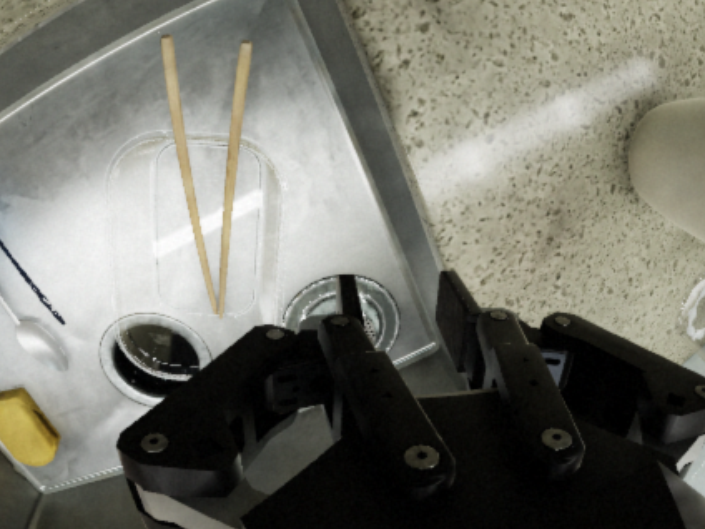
Which object lies further away from the lens, the spoon @ (39,336) or the surface at (431,102)?
=> spoon @ (39,336)
Which of these two is further from the camera: the surface at (566,64), the surface at (55,396)?
=> surface at (55,396)
Camera-to-surface at (627,271) range in centimetres?
=> 29
Tell me by how much the surface at (544,100) is farther from the camera than the surface at (576,413). Give it in centimetres.
=> 11
How far apart are the spoon @ (39,336) and the surface at (566,64) in real space, point to point in centimetres?
=> 50
